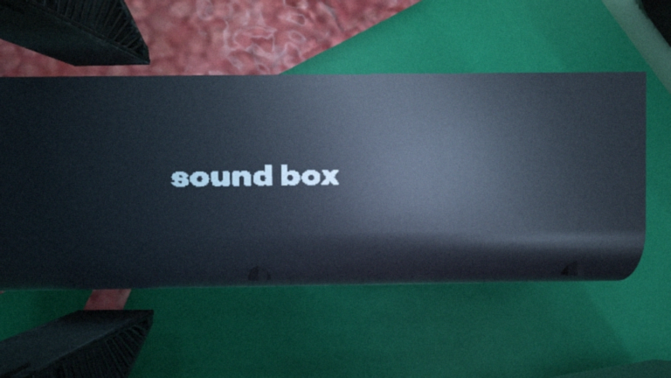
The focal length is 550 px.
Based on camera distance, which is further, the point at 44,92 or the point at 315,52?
the point at 315,52

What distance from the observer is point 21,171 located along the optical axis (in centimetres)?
15.1

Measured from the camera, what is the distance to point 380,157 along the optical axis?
15.3 cm

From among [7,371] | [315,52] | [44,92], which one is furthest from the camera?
[315,52]

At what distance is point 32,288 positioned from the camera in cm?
16.2

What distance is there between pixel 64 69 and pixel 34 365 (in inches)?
6.45

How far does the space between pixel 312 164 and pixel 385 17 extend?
0.128 m

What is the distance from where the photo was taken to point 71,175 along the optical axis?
151mm

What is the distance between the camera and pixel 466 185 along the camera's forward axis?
154 mm

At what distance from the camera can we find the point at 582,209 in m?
0.155

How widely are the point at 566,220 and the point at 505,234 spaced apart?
0.018 m

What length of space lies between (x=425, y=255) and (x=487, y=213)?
21 mm

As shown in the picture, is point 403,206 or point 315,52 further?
point 315,52

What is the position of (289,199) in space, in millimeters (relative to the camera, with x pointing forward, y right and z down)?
(153, -13, 3)

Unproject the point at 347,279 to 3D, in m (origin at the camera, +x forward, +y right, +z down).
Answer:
(0.161, 0.003, 0.026)

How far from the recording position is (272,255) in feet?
0.505

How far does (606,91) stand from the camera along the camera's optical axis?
154 millimetres
